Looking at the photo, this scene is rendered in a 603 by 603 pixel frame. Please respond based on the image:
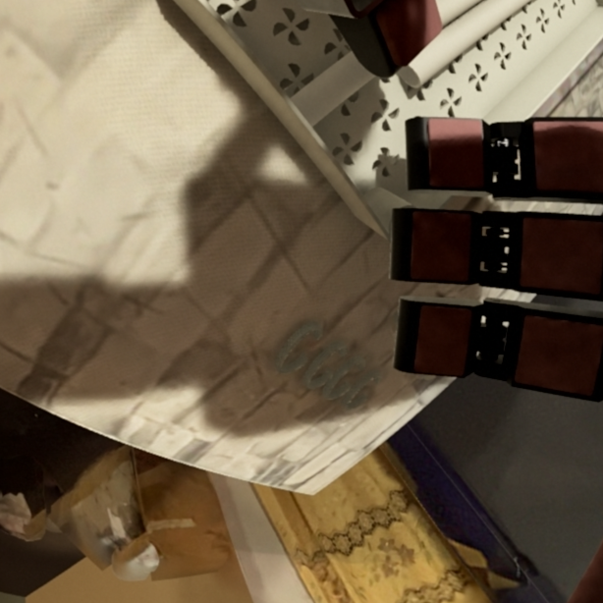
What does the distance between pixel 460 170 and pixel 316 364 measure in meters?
0.139

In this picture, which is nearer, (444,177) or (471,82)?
(444,177)

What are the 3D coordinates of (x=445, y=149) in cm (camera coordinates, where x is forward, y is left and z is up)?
(11.4, -4.8, 5.0)

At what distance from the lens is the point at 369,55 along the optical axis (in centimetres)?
9.3

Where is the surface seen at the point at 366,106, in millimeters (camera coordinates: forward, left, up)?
(143, -27, 80)

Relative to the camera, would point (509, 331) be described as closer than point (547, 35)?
Yes

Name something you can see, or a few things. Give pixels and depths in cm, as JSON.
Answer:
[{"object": "white tube", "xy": [428, 60], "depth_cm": 12.8}, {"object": "c-shaped clip", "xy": [317, 333], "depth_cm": 20.7}]

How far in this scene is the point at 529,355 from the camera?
11.3cm

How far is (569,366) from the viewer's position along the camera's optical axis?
0.343 feet

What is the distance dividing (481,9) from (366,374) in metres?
0.223

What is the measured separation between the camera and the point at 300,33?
0.382 ft

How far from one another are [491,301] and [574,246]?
0.037 meters

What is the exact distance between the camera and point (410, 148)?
12.2 cm

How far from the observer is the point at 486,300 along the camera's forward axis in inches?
5.18

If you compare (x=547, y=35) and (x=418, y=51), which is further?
(x=547, y=35)

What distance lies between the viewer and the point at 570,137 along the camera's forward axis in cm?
9.6

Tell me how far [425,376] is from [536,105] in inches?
7.76

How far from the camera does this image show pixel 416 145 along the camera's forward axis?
0.119 metres
